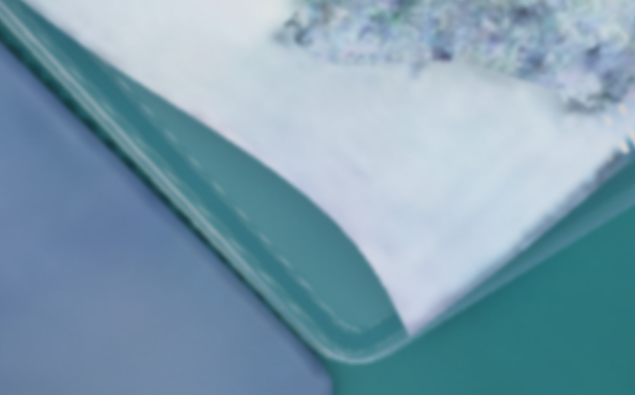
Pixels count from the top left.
Operator: How far are point (124,263) and point (229,365) from each other? I need it in centimetres. Reply in plain English.
Robot: I get 4.9 centimetres.
Operator: depth of point (122,152)
I need it in centimetres. Reply in plain English.
Robot: Somewhere near 25.9 centimetres.
Operator: What depth would a depth sensor at the camera report for point (229,365)? I need it in centimetres. Reply in plain English.
Robot: 28.2 centimetres.
Operator: Work out how far point (19,54) is from the camera's viewpoint. I need it in centimetres. Reply in plain English.
Robot: Approximately 24.8 centimetres.
